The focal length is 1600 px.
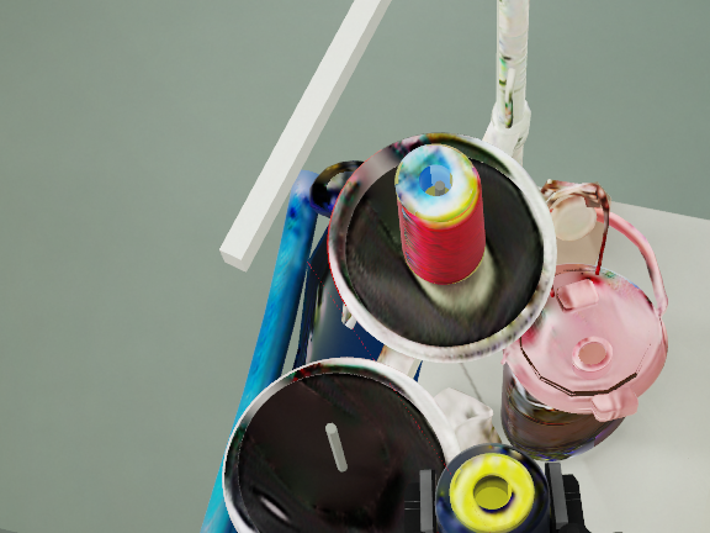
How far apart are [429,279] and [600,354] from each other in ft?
0.46

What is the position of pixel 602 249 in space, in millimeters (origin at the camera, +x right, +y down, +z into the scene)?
(150, -10, 970)

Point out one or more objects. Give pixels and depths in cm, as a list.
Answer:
- red thread cone (441, 257): 82.7 cm

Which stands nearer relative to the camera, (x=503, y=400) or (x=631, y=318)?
(x=631, y=318)

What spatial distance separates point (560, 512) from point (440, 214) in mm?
177

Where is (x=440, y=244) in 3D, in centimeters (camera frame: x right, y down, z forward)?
(4.3, -1.1, 80.8)

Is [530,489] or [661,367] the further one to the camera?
[661,367]

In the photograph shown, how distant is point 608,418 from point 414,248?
21.3 centimetres

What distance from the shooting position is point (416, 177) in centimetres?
78.5

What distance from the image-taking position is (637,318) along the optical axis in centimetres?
97.1

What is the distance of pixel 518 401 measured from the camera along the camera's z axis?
1011 mm

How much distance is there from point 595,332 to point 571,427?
0.09 meters

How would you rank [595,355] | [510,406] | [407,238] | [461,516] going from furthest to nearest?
[510,406] > [595,355] > [407,238] > [461,516]

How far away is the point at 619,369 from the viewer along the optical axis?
963mm

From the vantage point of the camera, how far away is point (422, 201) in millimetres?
782

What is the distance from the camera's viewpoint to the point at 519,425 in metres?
1.04

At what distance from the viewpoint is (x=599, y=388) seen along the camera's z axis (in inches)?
37.92

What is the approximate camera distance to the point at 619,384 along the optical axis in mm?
958
